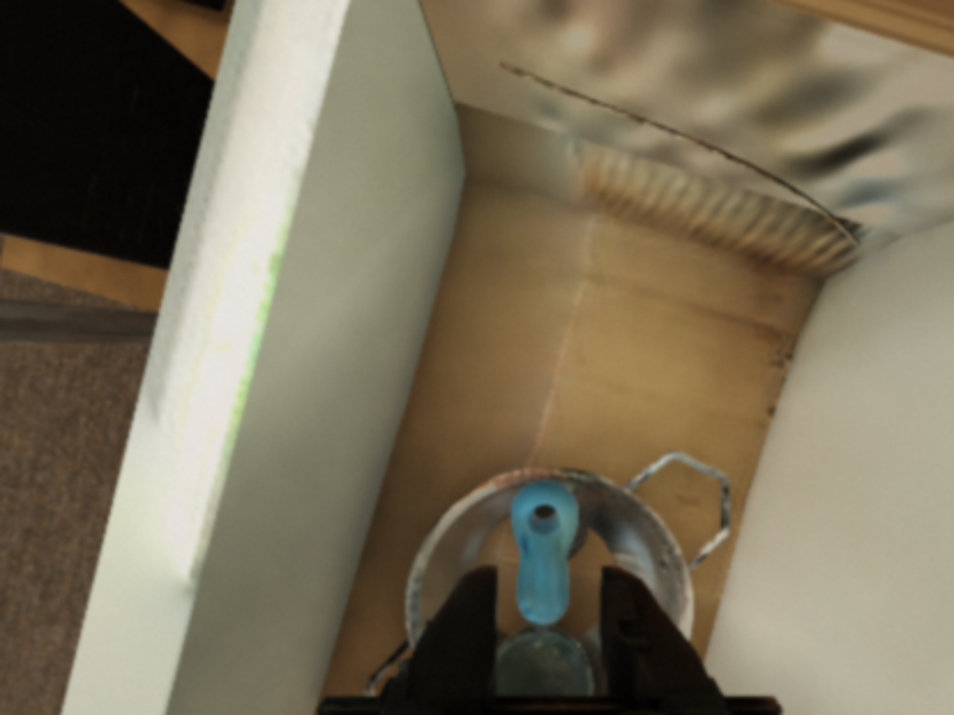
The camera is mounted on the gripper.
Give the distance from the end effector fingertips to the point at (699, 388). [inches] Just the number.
3.9
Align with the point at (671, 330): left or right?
right
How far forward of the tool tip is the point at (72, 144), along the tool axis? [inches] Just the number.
5.1
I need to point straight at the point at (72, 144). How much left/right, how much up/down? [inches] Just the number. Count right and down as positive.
-11.4, -8.2
